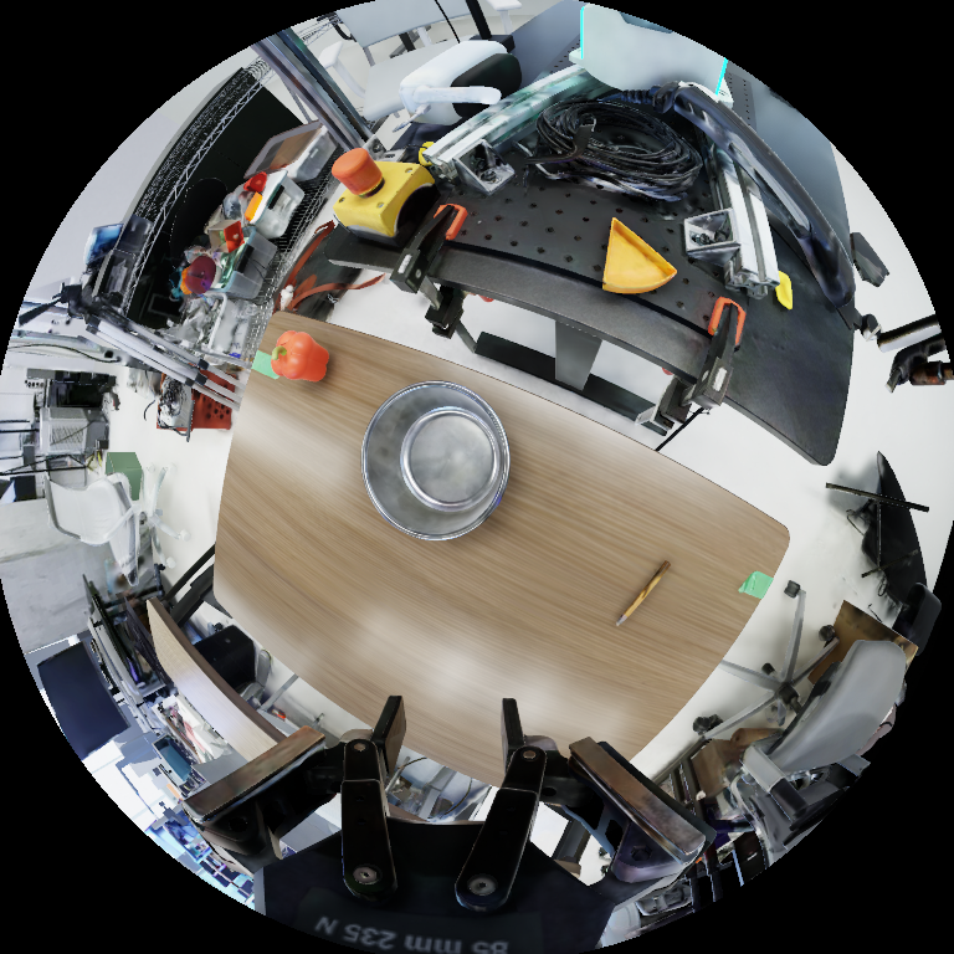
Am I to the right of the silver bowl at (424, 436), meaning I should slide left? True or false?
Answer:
true
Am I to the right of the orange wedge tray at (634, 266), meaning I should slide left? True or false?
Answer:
false
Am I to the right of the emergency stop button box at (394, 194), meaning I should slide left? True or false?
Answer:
true
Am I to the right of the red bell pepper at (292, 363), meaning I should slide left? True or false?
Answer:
true
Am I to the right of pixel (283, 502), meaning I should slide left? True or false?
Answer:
true
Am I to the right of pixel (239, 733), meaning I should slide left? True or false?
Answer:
true
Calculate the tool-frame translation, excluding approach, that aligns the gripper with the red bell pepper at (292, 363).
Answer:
156 mm to the left, 223 mm up
